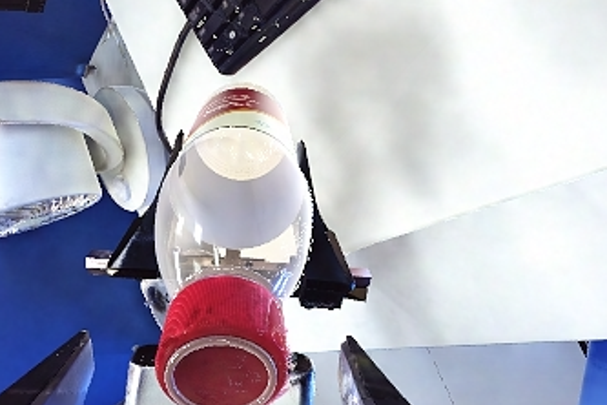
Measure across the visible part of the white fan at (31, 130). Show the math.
Actual span ≈ 20.4 cm
Endpoints: (21, 80), (50, 222)
Span in pixels = sqrt((50 - 21)^2 + (222 - 80)^2) = 145 px
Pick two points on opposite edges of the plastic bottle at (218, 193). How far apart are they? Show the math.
Actual span ≈ 5.7 cm
Endpoints: (160, 190), (311, 198)
Span in pixels = sqrt((311 - 160)^2 + (198 - 190)^2) = 151 px
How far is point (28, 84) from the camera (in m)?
0.463
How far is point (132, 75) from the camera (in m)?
0.638
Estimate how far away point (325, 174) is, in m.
0.347
